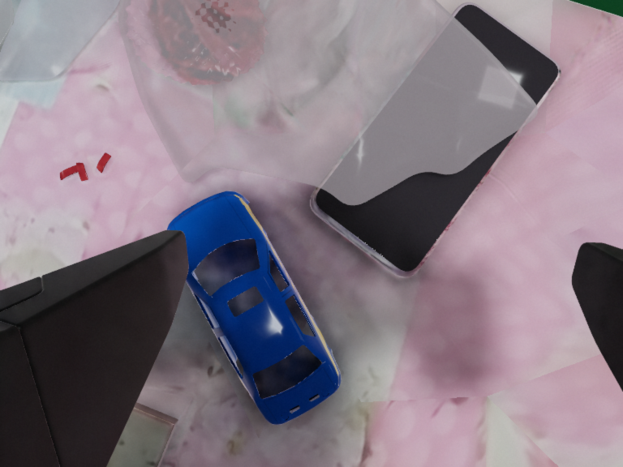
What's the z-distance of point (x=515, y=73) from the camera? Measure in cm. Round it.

Roughly 29cm.

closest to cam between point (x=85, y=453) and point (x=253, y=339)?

Point (x=85, y=453) is closer to the camera.

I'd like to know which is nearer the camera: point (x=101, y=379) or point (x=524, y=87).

Point (x=101, y=379) is in front.

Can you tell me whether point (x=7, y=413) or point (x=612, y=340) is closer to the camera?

That would be point (x=7, y=413).

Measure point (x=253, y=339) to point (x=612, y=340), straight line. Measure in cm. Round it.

18cm

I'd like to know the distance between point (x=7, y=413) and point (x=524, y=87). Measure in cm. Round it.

Estimated: 30cm.

